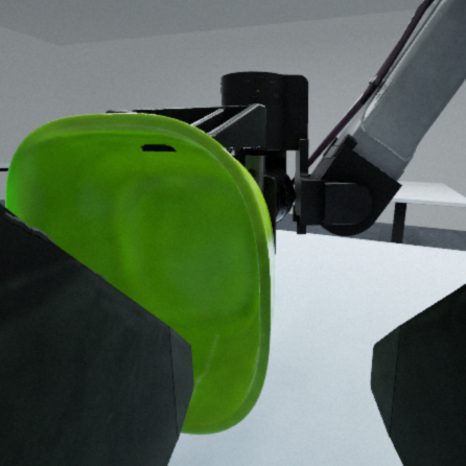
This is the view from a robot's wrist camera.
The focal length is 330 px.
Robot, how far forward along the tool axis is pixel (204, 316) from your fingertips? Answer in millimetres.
Looks like 56 millimetres.
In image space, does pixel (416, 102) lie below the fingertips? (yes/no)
No.
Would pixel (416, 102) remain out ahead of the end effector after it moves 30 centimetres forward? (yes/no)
no
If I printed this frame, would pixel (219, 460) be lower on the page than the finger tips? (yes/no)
Yes.
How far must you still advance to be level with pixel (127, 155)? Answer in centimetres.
Roughly 5.0 centimetres.
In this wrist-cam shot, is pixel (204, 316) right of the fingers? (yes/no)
no
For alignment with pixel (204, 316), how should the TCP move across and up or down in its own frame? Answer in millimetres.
Shift 31 millimetres to the left and 23 millimetres down.
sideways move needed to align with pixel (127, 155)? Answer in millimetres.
54 millimetres to the left or so.
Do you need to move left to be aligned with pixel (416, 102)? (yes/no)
no
